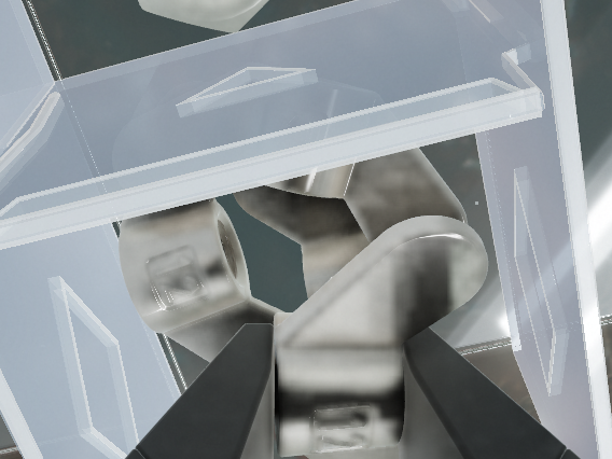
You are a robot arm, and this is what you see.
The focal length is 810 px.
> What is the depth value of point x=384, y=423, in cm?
10.2
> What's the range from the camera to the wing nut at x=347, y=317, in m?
0.098
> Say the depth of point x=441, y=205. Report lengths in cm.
11.7
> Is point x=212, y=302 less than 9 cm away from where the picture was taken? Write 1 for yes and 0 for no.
0
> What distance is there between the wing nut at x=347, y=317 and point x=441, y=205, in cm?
2.8
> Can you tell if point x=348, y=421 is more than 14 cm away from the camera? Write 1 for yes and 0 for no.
0
